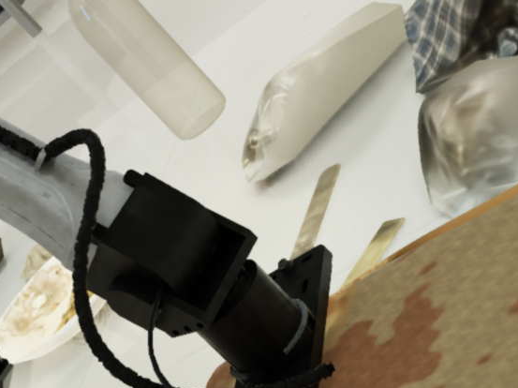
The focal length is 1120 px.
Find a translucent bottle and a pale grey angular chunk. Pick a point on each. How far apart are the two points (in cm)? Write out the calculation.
Translucent bottle: pixel (198, 98), depth ≈ 147.8 cm
Pale grey angular chunk: pixel (366, 48), depth ≈ 120.2 cm
Difference across the image ≈ 19.6 cm
Depth difference = 147.8 - 120.2 = 27.6 cm
Distance = √(difference across the image² + depth difference²) = √(19.6² + 27.6²) = 33.9 cm
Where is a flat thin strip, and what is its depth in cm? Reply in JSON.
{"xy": [318, 208], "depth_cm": 107.7}
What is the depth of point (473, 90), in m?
0.917
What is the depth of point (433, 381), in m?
0.657
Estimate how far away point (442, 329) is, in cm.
68.8
